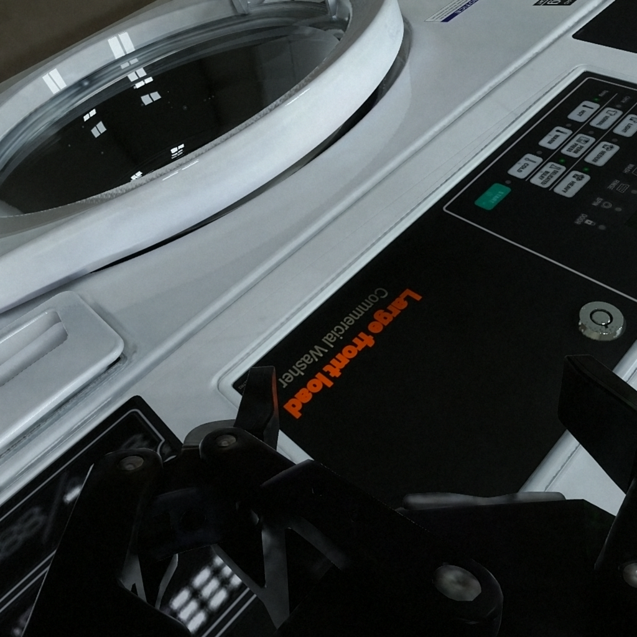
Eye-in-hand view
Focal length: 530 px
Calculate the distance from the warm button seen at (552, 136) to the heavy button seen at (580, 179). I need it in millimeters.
roughly 45 mm
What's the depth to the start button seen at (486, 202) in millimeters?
318 mm, roughly.
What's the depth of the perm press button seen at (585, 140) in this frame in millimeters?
It's roughly 337 mm from the lens.
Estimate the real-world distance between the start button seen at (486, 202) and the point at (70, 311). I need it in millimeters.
Looks like 261 mm.
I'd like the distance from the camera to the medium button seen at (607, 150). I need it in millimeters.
Its depth is about 329 mm.
